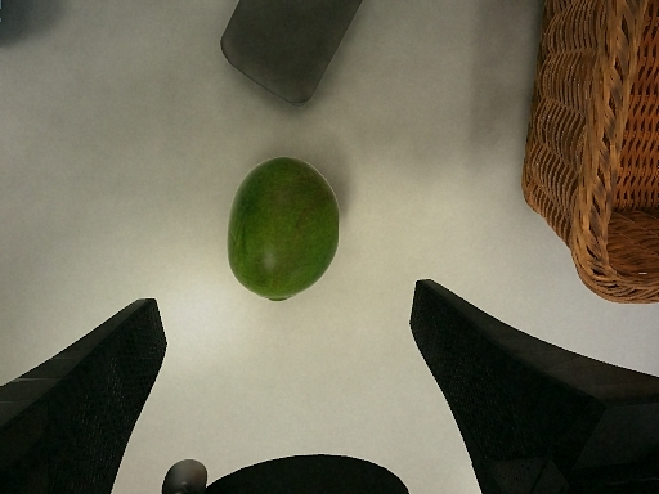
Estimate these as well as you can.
> How far must I translate sideways so my jaws align with the green fruit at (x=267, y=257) in centimeters?
1.2 cm to the left
> whats the distance to the surface at (x=102, y=228) from the gripper fingers
Use centimeters.
16.6 cm
> How would the gripper need to translate, in its own coordinates, for its tips to touch the surface at (x=187, y=209) in centimeters?
6.8 cm to the left / 0.2 cm up / 11.5 cm forward
> How far sideways must you move the gripper to be aligned with the surface at (x=431, y=200) in centimeters?
10.2 cm to the right
> How far forward of the tool tip is the green fruit, along the tool axis in centimeters?
4.9 cm
